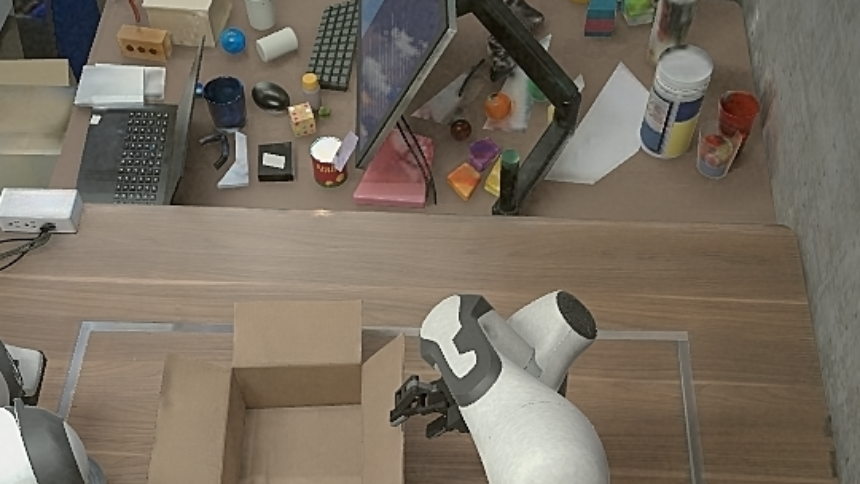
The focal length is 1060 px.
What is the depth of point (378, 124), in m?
1.92
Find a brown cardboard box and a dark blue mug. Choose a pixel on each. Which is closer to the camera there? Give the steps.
Brown cardboard box: pixel (317, 432), depth ≈ 172.4 cm
Dark blue mug: pixel (222, 109), depth ≈ 217.4 cm
Depths: 172.4 < 217.4
Closer to the camera: brown cardboard box
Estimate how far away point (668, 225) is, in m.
1.95
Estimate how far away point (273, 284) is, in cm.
188.9
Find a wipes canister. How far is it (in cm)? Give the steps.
Location: (682, 109)
Opposite edges: (659, 157), (691, 44)
Span in the image = √((691 − 659)² + (157 − 44)²) = 117 px
Real span ≈ 23.1 cm
Depth = focal length × real span ÷ span in the image = 1060 × 23.1 ÷ 117 = 209.3 cm
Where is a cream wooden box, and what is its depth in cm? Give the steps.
Location: (169, 8)
Opposite edges: (143, 1), (232, 8)
Span in the image = √((232 − 143)² + (8 − 1)²) = 89 px
Real span ≈ 20.9 cm
Depth = focal length × real span ÷ span in the image = 1060 × 20.9 ÷ 89 = 248.9 cm
